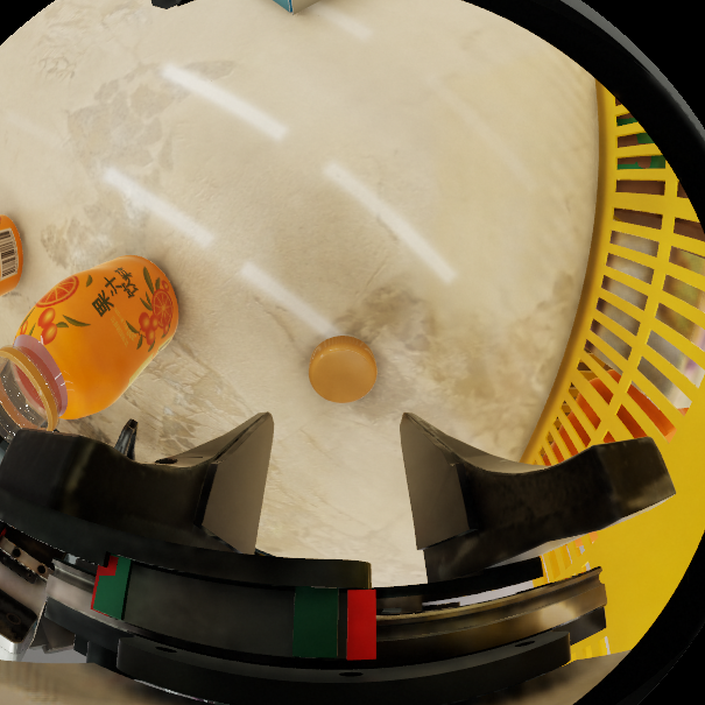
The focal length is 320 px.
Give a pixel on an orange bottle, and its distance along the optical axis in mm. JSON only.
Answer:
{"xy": [103, 301], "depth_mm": 104}

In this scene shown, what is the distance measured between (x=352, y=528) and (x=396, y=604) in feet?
0.784

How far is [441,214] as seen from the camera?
0.155 m

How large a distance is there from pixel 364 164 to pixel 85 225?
17.1cm

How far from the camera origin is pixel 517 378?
0.203 metres

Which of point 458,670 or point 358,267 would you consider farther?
point 358,267

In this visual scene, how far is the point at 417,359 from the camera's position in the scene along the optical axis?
0.631 feet

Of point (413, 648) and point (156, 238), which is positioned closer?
point (413, 648)

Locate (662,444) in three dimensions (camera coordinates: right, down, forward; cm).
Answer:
(14.9, 3.8, 9.4)

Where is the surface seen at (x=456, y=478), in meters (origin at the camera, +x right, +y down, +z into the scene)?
(0.030, 0.035, 0.082)

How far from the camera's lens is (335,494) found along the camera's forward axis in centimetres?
24.6

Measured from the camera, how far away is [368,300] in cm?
17.4

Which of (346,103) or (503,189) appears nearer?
(346,103)

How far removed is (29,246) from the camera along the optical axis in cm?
13.2

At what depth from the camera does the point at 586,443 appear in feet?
0.530

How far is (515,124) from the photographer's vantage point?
0.130 meters

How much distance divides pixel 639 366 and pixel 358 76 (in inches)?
8.29

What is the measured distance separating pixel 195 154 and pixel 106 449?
0.159 metres
